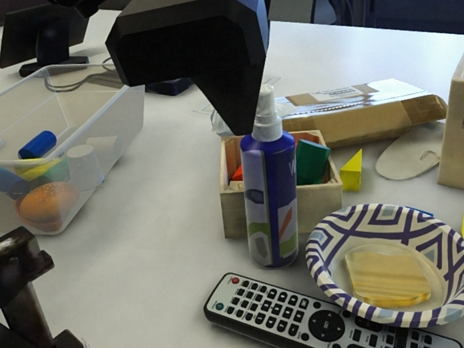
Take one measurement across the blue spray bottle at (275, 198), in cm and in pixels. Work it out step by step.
Real size: about 5.0 cm
Edges: (245, 202), (296, 197)
Apparent size = sqrt((296 - 245)^2 + (202 - 197)^2) = 51 px
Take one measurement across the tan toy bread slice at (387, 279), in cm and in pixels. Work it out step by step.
Real size: about 7.0 cm
Edges: (349, 279), (427, 279)
Apparent size = 427 - 349 = 78 px
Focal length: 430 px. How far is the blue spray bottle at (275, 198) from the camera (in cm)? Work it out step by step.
Distance from the camera = focal length * real size / apparent size = 430 * 5.0 / 51 = 42.2 cm
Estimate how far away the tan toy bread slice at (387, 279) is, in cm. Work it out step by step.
Distance from the camera = focal length * real size / apparent size = 430 * 7.0 / 78 = 38.6 cm
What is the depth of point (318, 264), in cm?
38.5
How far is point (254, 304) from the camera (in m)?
0.37
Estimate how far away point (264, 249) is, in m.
0.42
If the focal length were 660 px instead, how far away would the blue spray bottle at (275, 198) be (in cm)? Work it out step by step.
Distance from the camera = focal length * real size / apparent size = 660 * 5.0 / 51 = 64.7 cm
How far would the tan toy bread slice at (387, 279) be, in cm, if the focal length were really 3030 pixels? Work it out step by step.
Distance from the camera = focal length * real size / apparent size = 3030 * 7.0 / 78 = 271.9 cm
